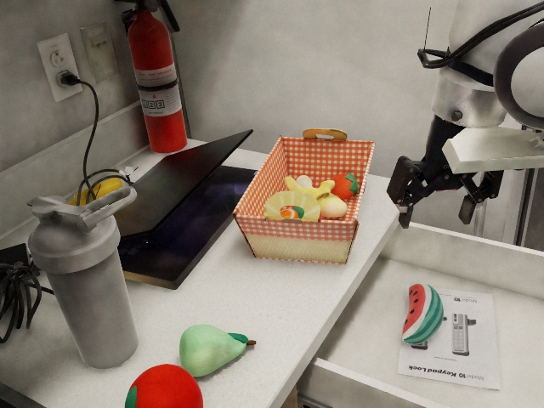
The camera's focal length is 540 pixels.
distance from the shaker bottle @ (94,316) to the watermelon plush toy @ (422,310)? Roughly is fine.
about 52 centimetres
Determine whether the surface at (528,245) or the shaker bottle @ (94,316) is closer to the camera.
the shaker bottle @ (94,316)
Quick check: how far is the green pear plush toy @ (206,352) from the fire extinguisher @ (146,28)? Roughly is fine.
about 70 centimetres
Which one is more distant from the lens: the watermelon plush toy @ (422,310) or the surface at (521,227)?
the surface at (521,227)
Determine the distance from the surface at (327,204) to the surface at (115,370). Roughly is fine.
about 43 centimetres
